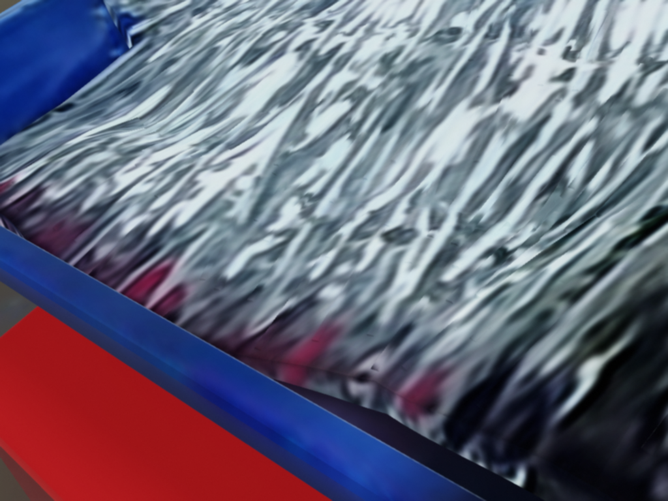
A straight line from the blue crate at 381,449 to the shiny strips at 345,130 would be 195mm long.
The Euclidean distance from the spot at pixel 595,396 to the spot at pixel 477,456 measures 37mm.
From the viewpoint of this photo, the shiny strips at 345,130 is 313mm away.
